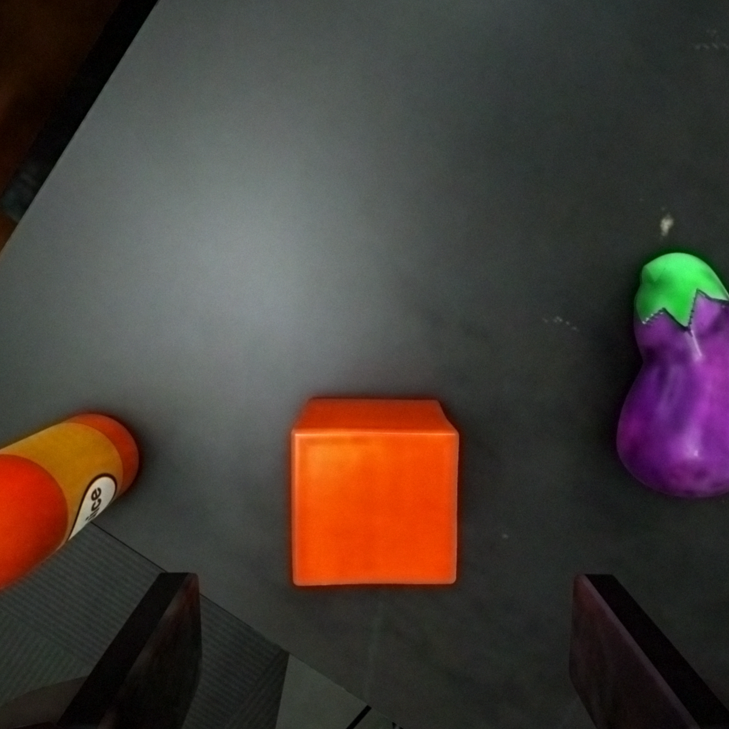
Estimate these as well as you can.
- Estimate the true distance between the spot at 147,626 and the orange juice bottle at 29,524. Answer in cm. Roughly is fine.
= 7
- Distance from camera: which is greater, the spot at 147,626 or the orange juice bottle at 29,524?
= orange juice bottle at 29,524
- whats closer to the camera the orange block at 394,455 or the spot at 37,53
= orange block at 394,455
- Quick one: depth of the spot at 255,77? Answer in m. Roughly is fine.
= 0.18
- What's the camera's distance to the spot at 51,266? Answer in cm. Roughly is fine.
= 19
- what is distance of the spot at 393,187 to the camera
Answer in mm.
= 189
